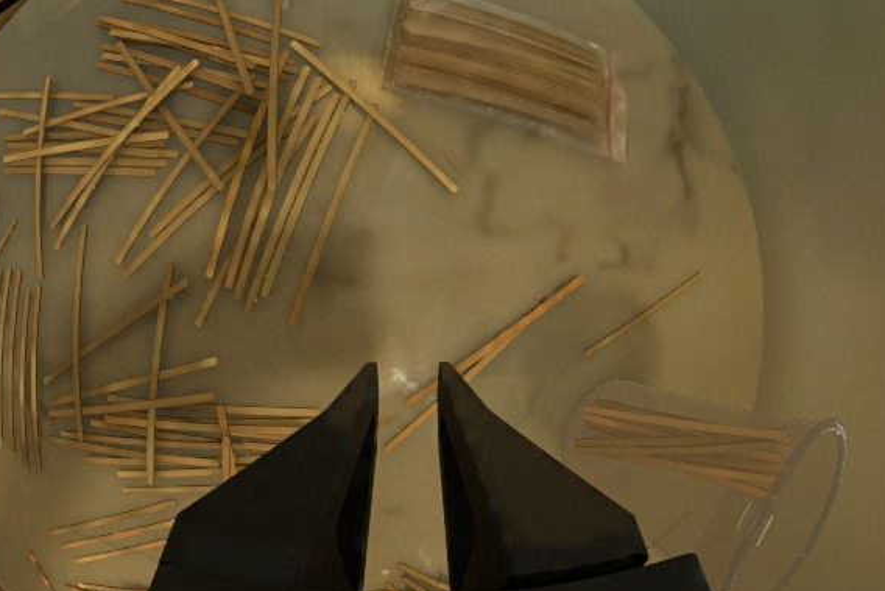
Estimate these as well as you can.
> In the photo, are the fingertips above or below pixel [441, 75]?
Below
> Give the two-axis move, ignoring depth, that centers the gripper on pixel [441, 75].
18 mm to the right, 84 mm up
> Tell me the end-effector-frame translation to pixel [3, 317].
268 mm to the left, 22 mm down, 51 mm forward
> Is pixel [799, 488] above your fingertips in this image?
No
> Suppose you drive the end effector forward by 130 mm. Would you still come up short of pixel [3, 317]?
No
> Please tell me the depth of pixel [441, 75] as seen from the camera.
213 mm
